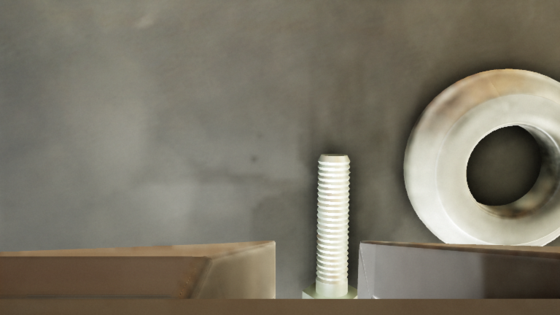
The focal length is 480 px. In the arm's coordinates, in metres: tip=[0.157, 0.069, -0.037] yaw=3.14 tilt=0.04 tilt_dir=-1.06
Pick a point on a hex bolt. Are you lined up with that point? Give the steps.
Hex bolt: pixel (329, 180)
Where the gripper would land: (310, 225)
Gap right in the image ≈ 0.005 m
Gap up in the image ≈ 0.014 m
Image right, in the arm's axes = (cos(yaw), sin(yaw)) = (cos(3.14), sin(3.14)) = (-1.000, 0.002)
Image up, in the arm's axes = (-sin(yaw), cos(yaw)) = (-0.002, -1.000)
Move = gap right * image right + gap up * image up = 0.005 * (-1.000, 0.002) + 0.014 * (-0.002, -1.000) = (-0.005, -0.014) m
New position = tip + move = (0.157, 0.069) + (-0.005, -0.014) = (0.152, 0.055) m
Length of the move = sqrt((-0.005)^2 + (-0.014)^2) = 0.015 m
Lined up (within 0.02 m)? 0.015 < 0.02, so yes
